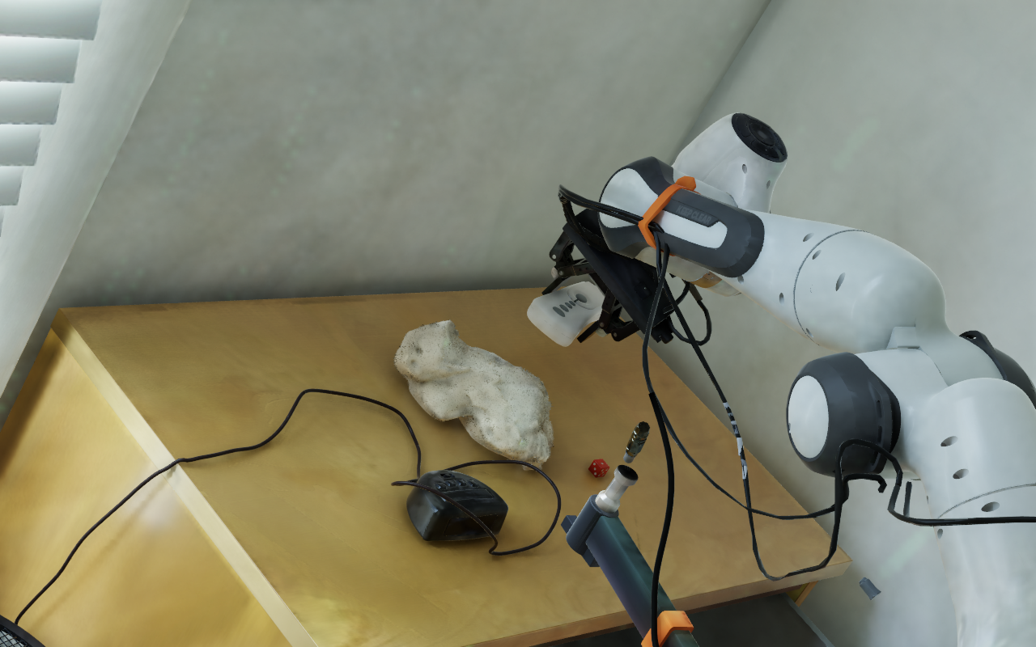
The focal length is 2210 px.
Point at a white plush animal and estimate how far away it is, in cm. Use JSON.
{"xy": [435, 359], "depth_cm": 227.1}
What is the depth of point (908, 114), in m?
2.490
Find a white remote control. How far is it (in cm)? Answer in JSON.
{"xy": [555, 321], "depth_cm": 238.2}
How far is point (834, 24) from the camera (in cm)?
255.3
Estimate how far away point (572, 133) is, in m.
2.529
